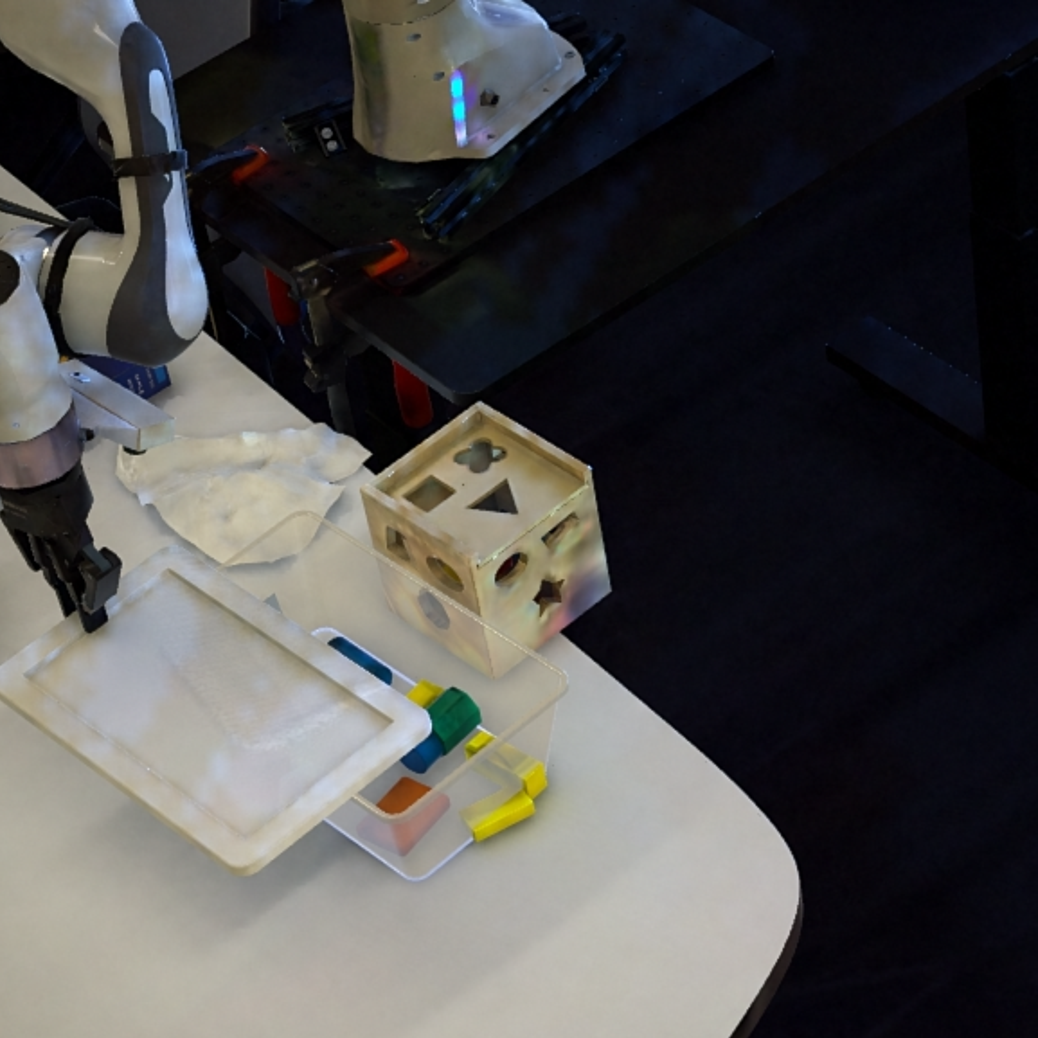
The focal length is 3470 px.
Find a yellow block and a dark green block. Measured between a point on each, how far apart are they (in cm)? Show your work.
Yellow block: pixel (508, 814), depth ≈ 280.0 cm
Dark green block: pixel (456, 716), depth ≈ 286.0 cm
Difference across the image ≈ 8.7 cm
Depth difference = 286.0 − 280.0 = 6.0 cm
Total distance = √(difference across the image² + depth difference²) = √(8.7² + 6.0²) = 10.6 cm
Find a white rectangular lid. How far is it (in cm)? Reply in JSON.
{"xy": [144, 691], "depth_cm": 279.5}
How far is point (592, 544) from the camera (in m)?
2.943
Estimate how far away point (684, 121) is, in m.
3.209
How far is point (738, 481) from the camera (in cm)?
417.9
